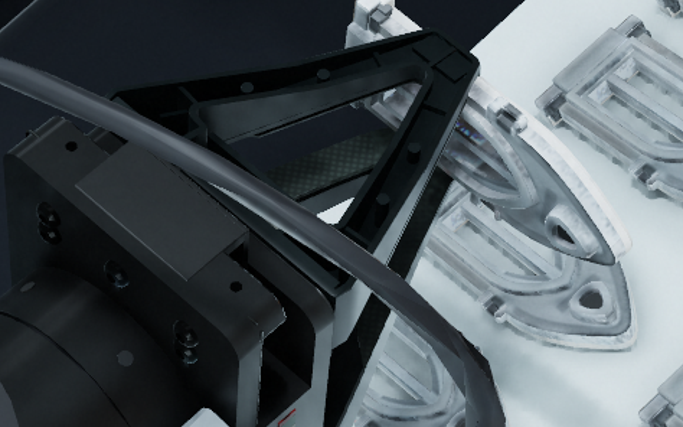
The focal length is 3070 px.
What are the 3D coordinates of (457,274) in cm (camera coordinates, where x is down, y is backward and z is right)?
(1.6, -78.0, 2.9)

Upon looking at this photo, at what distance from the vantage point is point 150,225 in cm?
58.7

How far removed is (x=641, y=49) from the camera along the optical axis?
798 mm

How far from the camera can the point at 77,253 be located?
60.2cm

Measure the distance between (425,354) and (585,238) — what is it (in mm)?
124

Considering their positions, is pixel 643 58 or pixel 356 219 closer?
pixel 356 219

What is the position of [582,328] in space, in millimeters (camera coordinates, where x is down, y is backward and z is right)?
(28, -752, 59)

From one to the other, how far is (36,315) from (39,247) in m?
0.017

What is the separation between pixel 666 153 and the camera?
0.774 metres

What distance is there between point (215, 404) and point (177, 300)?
0.028 meters

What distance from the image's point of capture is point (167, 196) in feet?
1.938

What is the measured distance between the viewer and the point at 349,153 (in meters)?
0.677

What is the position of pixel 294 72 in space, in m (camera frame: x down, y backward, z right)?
(-0.030, -0.646, -0.010)

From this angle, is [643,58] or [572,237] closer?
[572,237]

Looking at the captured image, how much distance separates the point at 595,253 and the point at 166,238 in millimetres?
110

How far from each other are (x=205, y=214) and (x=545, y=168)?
90 mm

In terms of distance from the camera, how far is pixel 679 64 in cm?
79.4

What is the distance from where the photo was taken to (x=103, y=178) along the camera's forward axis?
0.592 m

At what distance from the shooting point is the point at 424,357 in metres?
0.769
